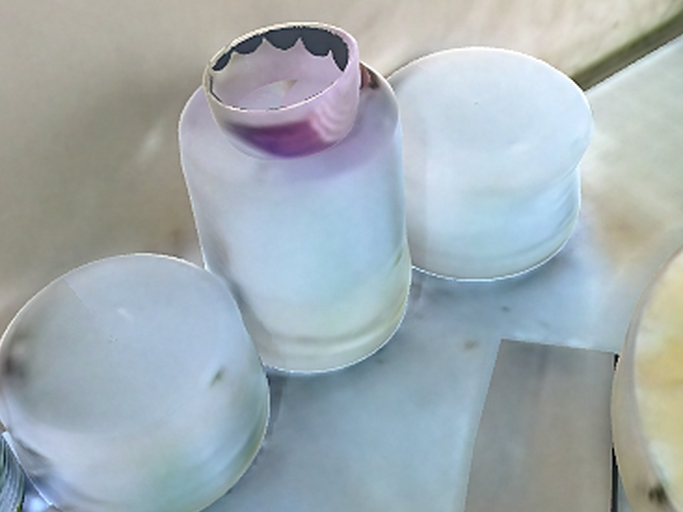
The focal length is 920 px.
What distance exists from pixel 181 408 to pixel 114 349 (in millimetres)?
68

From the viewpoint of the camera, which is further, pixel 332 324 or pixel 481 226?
pixel 481 226

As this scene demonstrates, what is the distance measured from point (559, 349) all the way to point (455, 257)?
105mm

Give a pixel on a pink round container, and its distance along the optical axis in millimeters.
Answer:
(242, 127), 539 millimeters

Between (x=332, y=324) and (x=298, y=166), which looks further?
(x=332, y=324)

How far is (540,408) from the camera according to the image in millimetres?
657

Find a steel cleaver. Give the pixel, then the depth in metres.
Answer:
(559,492), 0.612 metres

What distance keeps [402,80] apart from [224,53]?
21.0 cm

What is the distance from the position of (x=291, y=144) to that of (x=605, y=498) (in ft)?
1.002

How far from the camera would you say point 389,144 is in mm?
585

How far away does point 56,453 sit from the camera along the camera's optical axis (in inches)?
21.69

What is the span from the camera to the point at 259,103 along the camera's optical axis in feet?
1.957

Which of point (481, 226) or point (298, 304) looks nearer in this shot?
point (298, 304)

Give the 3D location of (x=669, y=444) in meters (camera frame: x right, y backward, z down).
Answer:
(0.199, -0.577, 0.115)

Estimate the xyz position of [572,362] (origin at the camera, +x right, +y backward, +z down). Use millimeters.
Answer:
(167, -683, 77)

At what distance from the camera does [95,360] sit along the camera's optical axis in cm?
58.6

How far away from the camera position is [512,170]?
677mm

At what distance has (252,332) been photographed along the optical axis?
2.182ft

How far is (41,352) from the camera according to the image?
59.3 cm
